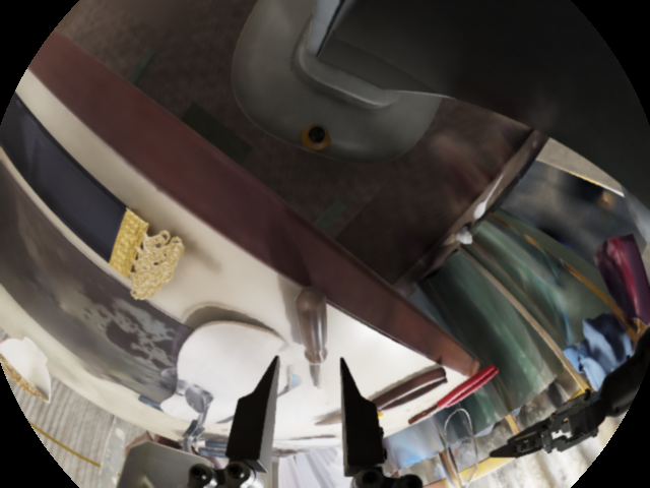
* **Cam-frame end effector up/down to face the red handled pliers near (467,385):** down
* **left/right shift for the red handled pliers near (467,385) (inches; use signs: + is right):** 8.1
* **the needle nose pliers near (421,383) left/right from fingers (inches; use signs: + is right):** 4.1
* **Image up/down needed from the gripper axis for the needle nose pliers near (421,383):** down
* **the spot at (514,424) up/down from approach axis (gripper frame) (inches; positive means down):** 10.4
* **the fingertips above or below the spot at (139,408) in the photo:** above
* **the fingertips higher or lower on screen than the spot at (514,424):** higher
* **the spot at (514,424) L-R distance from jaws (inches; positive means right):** 12.7
